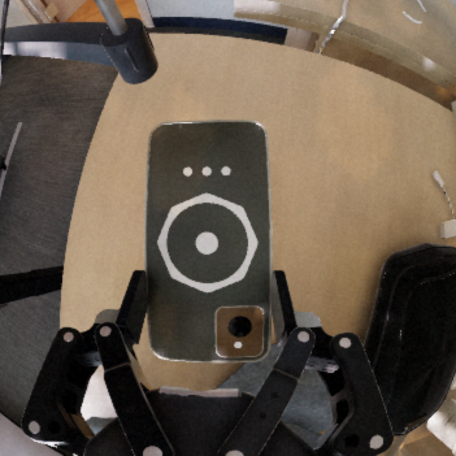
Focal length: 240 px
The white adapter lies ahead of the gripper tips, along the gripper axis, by 3.3 inches.
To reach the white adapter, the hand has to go right.
